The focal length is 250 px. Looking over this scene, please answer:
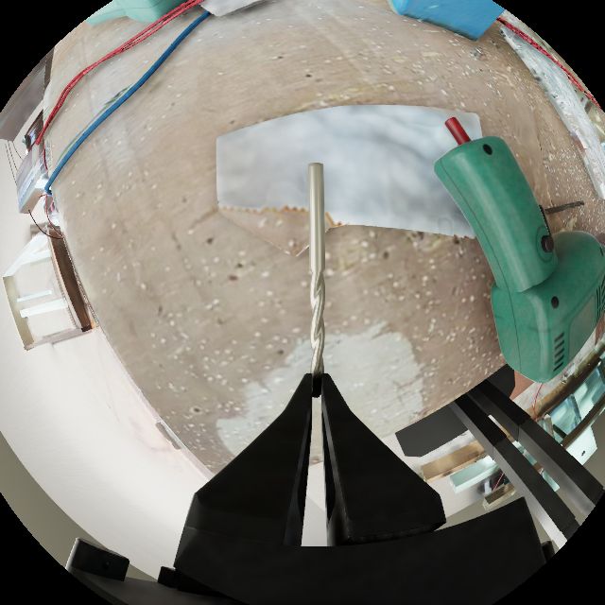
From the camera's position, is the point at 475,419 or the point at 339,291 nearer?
the point at 339,291

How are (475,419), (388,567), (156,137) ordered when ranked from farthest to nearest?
(475,419) > (156,137) > (388,567)

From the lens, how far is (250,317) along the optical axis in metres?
0.14

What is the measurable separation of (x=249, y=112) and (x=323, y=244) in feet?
0.32

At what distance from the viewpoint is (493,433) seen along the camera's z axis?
465 millimetres

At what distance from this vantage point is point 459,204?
0.10 m

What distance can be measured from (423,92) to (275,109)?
9.7 centimetres

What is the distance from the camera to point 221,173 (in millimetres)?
113

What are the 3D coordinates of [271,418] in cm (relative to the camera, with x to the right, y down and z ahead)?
(-2.0, 7.6, 14.8)

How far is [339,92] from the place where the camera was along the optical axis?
107 millimetres

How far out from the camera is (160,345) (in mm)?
140

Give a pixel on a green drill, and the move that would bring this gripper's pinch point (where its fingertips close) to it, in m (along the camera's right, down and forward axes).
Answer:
(556, 314), offset (0.118, -0.031, -0.033)

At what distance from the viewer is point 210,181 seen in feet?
0.39

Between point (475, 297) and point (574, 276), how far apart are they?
0.07 meters

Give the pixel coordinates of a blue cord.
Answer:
(114, 108)

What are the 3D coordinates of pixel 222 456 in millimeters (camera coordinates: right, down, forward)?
(-62, 119, 158)

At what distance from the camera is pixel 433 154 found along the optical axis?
4.23 inches

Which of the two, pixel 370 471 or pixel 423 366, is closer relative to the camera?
pixel 370 471

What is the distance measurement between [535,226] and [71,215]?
0.30 meters
